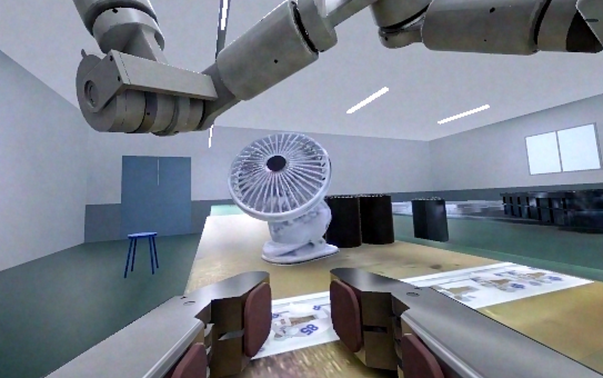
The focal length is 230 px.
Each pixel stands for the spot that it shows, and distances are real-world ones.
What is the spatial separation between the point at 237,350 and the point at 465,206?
100.0 centimetres

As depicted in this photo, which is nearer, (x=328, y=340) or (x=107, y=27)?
(x=328, y=340)

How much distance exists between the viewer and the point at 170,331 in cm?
7.7

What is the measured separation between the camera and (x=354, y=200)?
38.9cm

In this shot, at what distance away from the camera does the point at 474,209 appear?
0.912m

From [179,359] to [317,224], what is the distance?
0.262m

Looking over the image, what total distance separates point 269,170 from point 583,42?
281 millimetres

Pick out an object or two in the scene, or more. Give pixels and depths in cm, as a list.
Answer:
- white desk fan [272,171]: 30.2 cm
- white label strip [458,278]: 22.5 cm

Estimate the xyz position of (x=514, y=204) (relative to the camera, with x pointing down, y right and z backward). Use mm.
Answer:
(43, 650, -736)

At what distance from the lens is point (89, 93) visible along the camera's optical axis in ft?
0.835

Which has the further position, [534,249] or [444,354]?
[534,249]

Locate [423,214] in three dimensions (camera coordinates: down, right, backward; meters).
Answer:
(0.047, 0.237, -0.465)

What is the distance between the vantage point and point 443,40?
8.54 inches

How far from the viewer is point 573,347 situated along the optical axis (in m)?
0.130

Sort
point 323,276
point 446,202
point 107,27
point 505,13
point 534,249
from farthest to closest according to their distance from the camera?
1. point 446,202
2. point 534,249
3. point 107,27
4. point 323,276
5. point 505,13

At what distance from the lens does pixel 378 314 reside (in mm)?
112

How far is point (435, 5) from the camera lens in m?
0.211

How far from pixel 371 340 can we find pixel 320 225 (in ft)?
0.710
